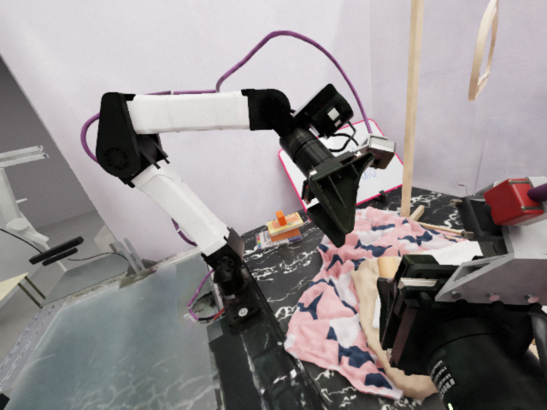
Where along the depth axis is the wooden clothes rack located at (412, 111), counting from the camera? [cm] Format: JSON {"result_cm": 45.1}
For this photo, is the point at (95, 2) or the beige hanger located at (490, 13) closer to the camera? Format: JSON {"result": "beige hanger located at (490, 13)"}
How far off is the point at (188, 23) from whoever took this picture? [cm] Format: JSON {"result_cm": 55.7}
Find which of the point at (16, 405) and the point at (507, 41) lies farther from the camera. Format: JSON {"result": "point at (507, 41)"}
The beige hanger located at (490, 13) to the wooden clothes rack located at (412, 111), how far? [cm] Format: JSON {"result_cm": 22.8}
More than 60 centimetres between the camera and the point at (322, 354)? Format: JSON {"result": false}
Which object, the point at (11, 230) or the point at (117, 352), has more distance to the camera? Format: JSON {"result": "point at (11, 230)"}
